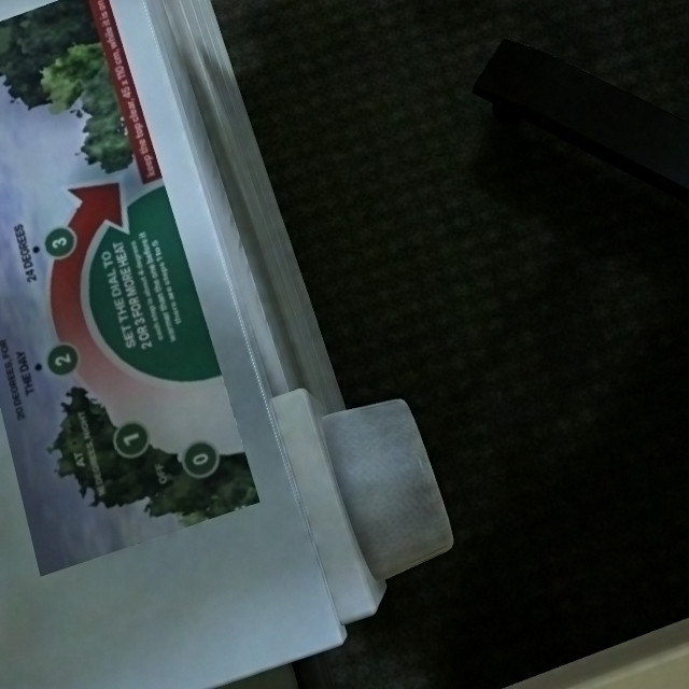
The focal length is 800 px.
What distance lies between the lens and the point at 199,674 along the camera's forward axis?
252 mm

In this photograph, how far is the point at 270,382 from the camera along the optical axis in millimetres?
289

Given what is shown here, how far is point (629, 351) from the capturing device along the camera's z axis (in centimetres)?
86.4

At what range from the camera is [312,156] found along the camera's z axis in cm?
94.4

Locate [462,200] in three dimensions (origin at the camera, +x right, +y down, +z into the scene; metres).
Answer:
(0.135, -0.165, 0.916)

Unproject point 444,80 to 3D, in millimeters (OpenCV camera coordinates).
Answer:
(118, -314, 948)

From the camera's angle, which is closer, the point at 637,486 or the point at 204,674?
the point at 204,674

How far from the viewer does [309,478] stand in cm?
26.5

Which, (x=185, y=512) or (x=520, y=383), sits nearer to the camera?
(x=185, y=512)

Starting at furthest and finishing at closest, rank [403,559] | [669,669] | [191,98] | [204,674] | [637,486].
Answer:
[637,486] > [191,98] > [403,559] > [204,674] > [669,669]

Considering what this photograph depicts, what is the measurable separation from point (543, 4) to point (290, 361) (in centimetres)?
76.1

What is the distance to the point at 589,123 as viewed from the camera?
0.832m

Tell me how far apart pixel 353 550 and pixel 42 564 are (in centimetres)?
10.3

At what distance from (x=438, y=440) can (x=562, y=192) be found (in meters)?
0.317

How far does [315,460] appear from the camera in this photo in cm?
26.6

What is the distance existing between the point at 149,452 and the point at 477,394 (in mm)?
639

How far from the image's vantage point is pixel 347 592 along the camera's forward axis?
258mm

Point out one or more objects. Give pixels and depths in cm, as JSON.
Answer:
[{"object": "knob", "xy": [387, 448], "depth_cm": 27.4}]
